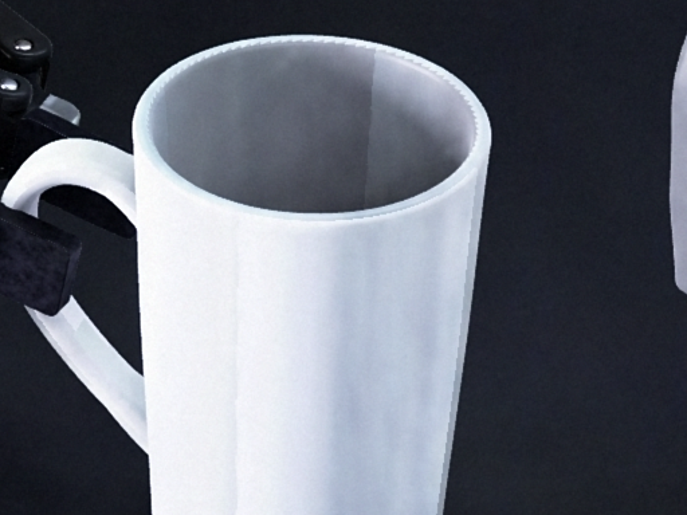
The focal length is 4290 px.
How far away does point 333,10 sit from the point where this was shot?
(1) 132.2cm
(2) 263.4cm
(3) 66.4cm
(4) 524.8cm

1

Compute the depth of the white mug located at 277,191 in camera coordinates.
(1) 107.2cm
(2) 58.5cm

1

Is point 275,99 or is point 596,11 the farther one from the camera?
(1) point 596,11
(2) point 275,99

1

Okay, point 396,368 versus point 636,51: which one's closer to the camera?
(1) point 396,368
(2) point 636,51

1

